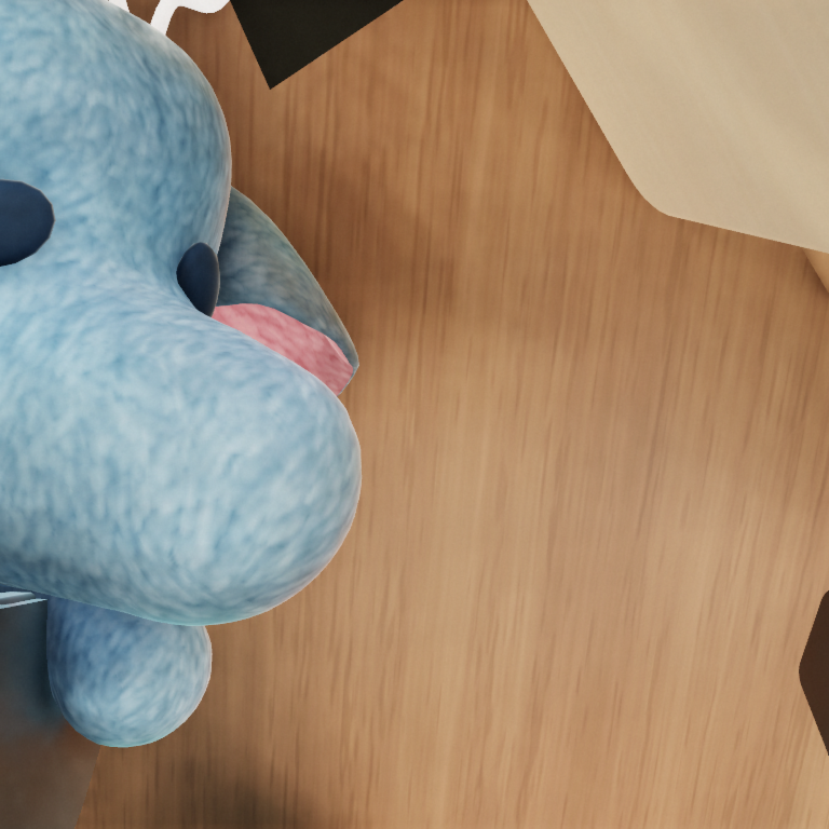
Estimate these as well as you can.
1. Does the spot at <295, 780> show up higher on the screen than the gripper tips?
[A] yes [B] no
B
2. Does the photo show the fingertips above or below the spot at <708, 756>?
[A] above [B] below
A
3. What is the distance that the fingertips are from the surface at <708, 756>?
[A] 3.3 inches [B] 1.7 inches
A
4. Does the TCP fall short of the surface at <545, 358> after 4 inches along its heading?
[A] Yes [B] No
B
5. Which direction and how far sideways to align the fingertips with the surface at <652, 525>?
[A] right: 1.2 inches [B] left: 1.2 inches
A
